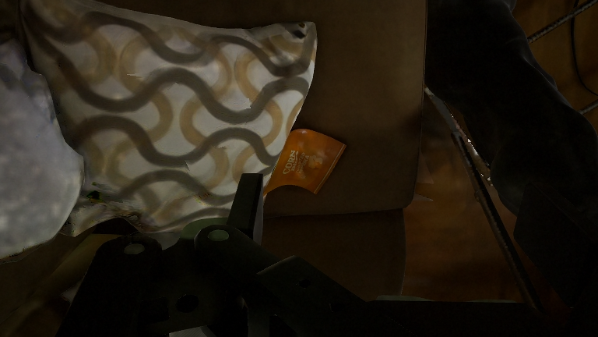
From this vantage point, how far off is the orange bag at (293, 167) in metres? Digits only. 0.934
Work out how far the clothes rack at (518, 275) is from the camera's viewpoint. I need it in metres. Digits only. 0.840
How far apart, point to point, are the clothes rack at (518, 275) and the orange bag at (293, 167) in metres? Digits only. 0.451
